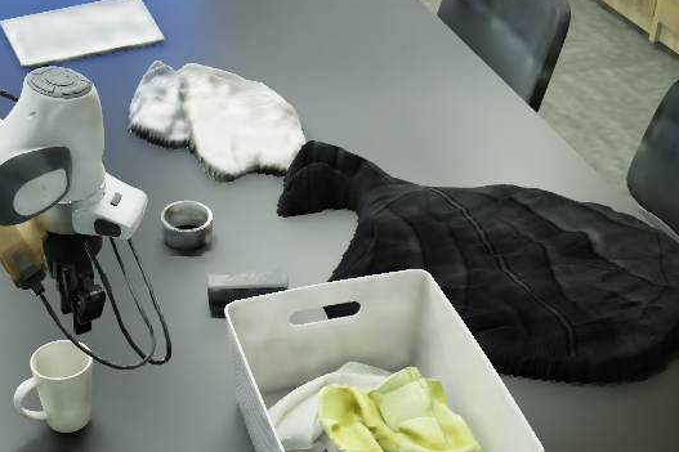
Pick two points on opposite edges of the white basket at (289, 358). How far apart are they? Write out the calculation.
Actual size: about 32.0 cm
Edge pixels: (255, 448), (511, 395)
Apparent size = sqrt((511 - 255)^2 + (448 - 395)^2) = 261 px
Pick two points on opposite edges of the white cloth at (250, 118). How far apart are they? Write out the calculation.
Actual size: about 20.4 cm
Edge pixels: (186, 125), (296, 114)
Apparent size = sqrt((296 - 186)^2 + (125 - 114)^2) = 111 px
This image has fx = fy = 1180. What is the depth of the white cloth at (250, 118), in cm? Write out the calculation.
Distance from the camera = focal length * actual size / apparent size = 1180 * 20.4 / 111 = 216.9 cm
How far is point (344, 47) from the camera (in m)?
2.50
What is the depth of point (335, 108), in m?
2.29
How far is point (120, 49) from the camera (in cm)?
251.7
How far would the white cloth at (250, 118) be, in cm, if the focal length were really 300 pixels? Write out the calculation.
Distance from the camera = focal length * actual size / apparent size = 300 * 20.4 / 111 = 55.1 cm
